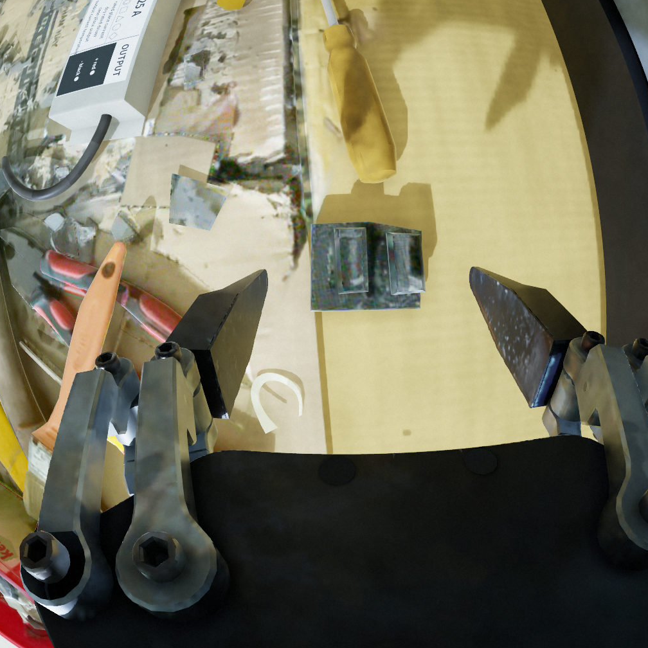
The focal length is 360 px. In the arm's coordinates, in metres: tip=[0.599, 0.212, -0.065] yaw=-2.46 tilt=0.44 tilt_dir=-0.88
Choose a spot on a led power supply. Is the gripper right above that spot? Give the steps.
Led power supply: pixel (124, 11)
Spot straight below the gripper: (365, 273)
Gap right in the picture ≈ -0.143 m
Gap up in the picture ≈ 0.168 m
Picture right, in the arm's axes = (cos(yaw), sin(yaw)) = (cos(-2.46), sin(-2.46)) = (-0.777, -0.630)
Picture up, in the arm's axes = (-sin(yaw), cos(yaw)) = (0.630, -0.777)
Move = gap right × picture right + gap up × picture up = -0.143 × (-0.777, -0.630) + 0.168 × (0.630, -0.777) = (0.217, -0.040) m
Target = tip + move = (0.599, 0.212) + (0.217, -0.040) = (0.816, 0.172) m
Length of the move = √(0.217² + (-0.040)²) = 0.221 m
Lined up (within 0.02 m)? 0.221 ≥ 0.02, so no
